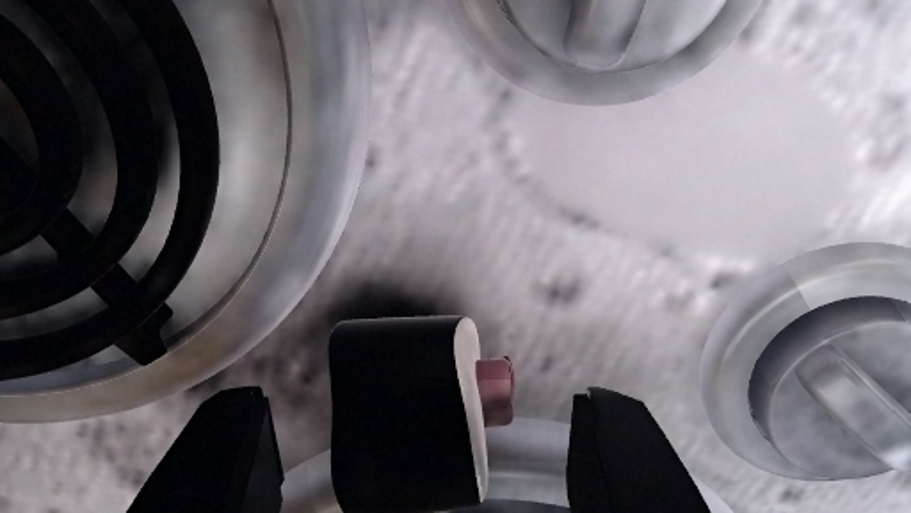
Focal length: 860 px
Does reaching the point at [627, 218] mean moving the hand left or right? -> Right
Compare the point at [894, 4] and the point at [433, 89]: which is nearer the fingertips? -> The point at [433, 89]
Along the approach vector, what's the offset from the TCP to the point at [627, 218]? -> 2.4 cm
